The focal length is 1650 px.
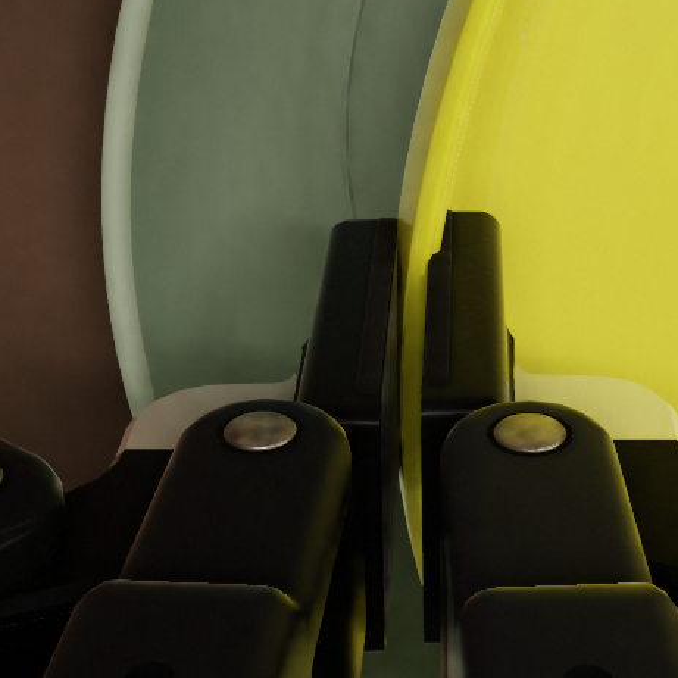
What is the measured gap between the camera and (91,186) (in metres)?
0.20

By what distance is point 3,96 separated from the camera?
18.9 centimetres

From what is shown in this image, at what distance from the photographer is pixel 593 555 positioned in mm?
98

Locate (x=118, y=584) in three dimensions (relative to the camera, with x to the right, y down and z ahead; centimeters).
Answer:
(-1.2, 1.3, 9.1)

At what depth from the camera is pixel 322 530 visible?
0.10 meters

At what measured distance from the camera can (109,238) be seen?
168 mm

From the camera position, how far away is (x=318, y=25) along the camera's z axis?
0.19 meters

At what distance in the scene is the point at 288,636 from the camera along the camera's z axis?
89 millimetres

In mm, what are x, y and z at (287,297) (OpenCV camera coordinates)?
(-6, -5, 201)

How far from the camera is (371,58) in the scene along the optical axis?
0.20m

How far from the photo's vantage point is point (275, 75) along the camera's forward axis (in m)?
0.19

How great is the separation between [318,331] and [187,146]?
0.05 m

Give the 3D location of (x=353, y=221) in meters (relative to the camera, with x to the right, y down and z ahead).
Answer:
(0.001, -0.011, 0.149)

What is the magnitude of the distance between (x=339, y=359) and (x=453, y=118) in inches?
0.93
